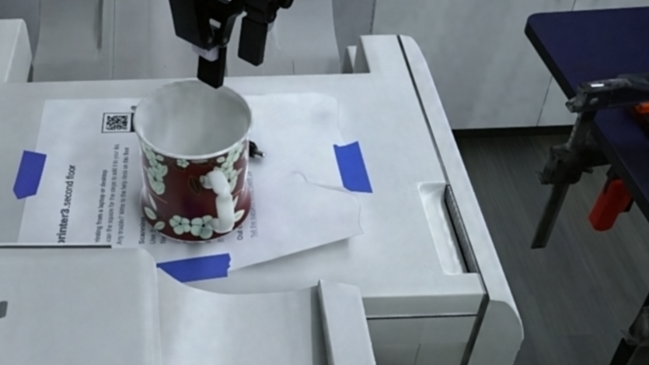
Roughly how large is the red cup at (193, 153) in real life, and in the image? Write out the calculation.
True size: about 12.9 cm
Edge pixels: (193, 80), (193, 241)
Size in pixels = 241 - 80 = 161 px
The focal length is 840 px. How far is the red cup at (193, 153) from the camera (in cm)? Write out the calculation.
Distance from the camera = focal length * true size / size in pixels = 840 * 12.9 / 161 = 67.3 cm
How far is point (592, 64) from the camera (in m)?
0.932
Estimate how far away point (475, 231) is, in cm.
68.8
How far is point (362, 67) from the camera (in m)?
0.880
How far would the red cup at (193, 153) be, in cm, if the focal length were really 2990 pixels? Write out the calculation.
Distance from the camera = focal length * true size / size in pixels = 2990 * 12.9 / 161 = 239.6 cm
